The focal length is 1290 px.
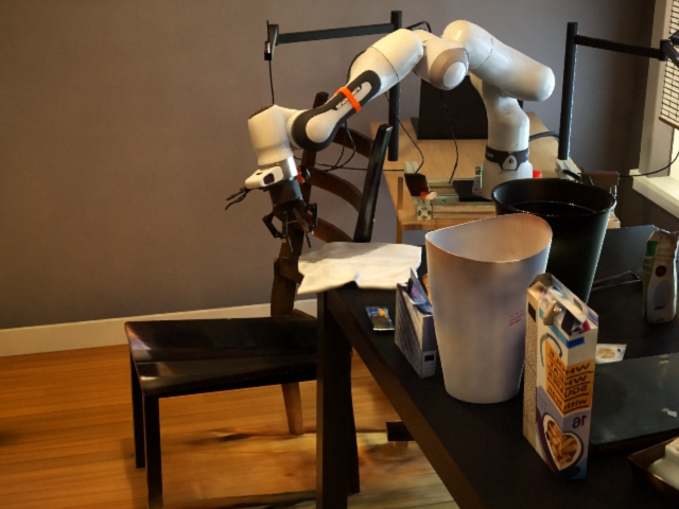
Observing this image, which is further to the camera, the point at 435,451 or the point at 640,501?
the point at 435,451

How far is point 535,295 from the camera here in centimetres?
226.5

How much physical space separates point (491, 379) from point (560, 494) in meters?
0.338

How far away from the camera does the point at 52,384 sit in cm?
421.8

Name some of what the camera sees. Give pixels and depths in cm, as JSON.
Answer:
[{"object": "white towel", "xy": [367, 268], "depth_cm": 313.1}, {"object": "upright box", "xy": [418, 343], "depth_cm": 260.5}, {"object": "black chair", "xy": [221, 363], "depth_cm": 335.8}, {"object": "white bin", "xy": [484, 288], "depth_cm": 238.3}, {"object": "tall food carton", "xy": [556, 401], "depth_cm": 222.0}]

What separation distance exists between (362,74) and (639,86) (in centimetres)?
188.7

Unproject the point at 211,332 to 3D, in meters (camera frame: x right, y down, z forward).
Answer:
(-0.351, 0.214, 3.535)

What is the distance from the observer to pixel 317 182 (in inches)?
141.39

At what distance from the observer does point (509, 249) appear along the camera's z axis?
100.96 inches

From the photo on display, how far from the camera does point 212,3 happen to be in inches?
164.42

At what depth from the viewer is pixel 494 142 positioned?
351.7 cm

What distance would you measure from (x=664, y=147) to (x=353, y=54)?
3.834ft

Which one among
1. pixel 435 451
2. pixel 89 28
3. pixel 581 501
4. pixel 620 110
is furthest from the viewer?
pixel 620 110

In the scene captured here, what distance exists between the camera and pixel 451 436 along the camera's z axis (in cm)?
239.0

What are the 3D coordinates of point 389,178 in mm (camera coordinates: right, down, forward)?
(152, -229, 3880)

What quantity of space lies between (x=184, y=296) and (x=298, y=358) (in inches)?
47.83

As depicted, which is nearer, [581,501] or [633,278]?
[581,501]

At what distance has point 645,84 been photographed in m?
4.606
